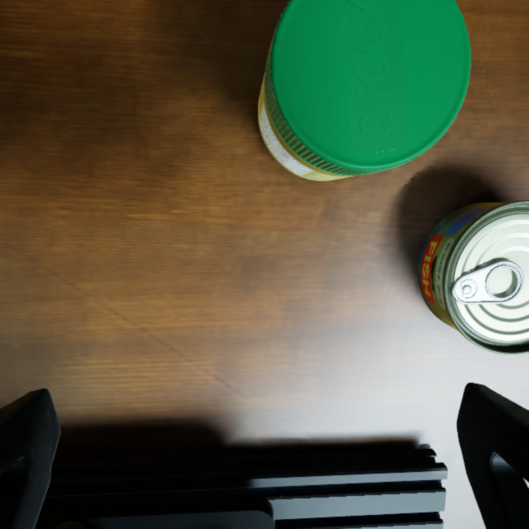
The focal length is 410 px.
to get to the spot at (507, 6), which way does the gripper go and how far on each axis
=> 126 mm to the right, 106 mm up, 171 mm forward
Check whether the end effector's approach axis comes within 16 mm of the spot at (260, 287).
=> no
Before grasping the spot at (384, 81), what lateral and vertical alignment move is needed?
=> 40 mm to the right, 73 mm up
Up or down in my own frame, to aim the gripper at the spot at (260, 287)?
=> down
